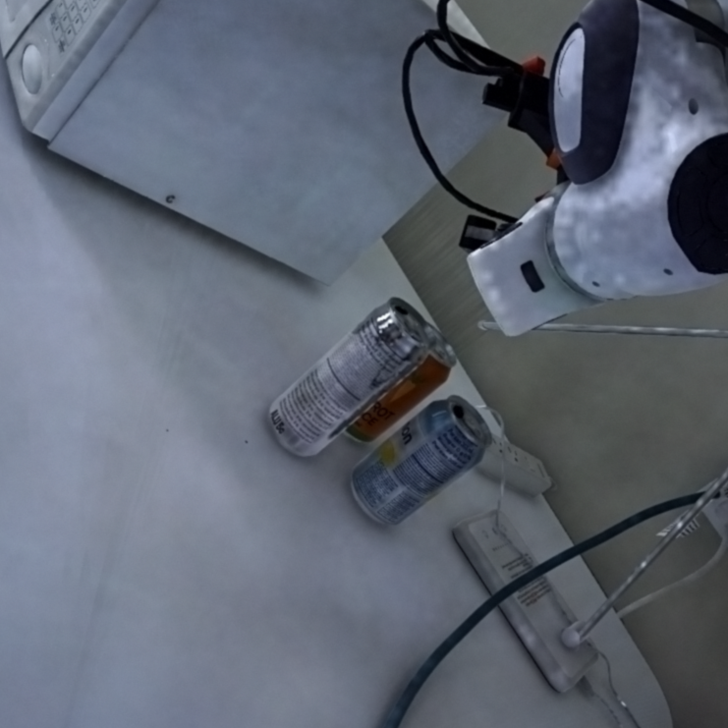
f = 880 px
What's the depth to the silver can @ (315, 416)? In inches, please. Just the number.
28.4

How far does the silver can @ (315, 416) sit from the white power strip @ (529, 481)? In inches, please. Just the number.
16.0

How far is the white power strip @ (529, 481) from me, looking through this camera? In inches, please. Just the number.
40.9

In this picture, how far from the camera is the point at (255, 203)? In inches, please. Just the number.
34.3

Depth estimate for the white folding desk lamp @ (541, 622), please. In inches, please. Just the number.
33.0

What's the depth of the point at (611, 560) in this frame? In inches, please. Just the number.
41.3

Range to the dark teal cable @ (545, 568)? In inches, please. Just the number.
31.0

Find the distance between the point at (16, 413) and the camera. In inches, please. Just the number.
21.6

